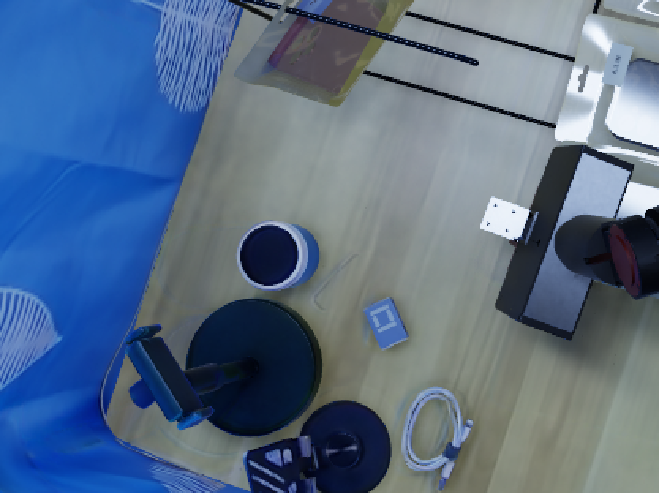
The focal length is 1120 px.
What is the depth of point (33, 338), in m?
0.93
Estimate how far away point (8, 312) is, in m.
0.87
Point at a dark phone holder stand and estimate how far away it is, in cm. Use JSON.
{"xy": [266, 378], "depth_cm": 104.3}
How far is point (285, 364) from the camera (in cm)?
104.1
